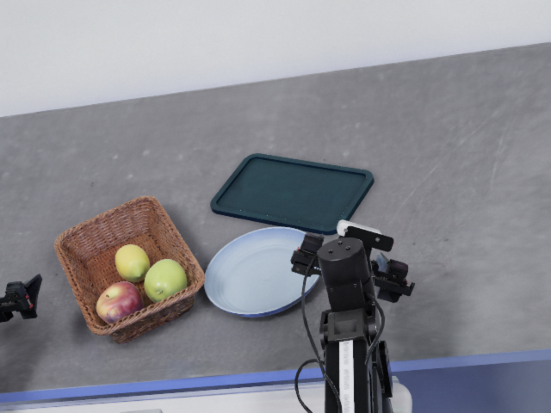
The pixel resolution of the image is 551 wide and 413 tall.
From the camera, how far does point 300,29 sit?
2103 mm

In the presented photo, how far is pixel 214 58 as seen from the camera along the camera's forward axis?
2175mm

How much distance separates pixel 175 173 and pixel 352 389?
2.866 feet

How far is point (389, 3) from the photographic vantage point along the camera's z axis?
6.688 feet

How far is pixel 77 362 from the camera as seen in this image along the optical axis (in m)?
1.703

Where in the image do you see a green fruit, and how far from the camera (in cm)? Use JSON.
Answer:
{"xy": [171, 273], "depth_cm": 168.3}

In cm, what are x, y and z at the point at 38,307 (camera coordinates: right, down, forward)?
(-40.5, 17.3, 182.8)

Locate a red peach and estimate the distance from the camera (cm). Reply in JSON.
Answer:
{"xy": [127, 301], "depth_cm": 166.6}

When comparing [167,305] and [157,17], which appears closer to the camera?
[167,305]

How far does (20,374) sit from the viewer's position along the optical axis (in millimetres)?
1715

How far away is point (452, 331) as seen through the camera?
1.560 meters

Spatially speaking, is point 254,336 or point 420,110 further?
point 420,110

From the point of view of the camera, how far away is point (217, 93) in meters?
2.198

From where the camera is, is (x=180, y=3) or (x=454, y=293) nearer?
(x=454, y=293)

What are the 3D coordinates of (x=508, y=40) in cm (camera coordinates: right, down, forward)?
(44.7, -32.0, 205.6)

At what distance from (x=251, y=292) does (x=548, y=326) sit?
0.471 m

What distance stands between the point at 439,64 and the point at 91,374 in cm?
90.8

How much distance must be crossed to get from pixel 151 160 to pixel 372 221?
510mm

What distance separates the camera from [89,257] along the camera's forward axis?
187.6 cm

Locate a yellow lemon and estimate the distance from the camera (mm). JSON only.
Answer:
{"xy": [136, 258], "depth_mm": 1758}

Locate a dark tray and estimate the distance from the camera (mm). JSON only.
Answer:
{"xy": [294, 182], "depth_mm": 1905}
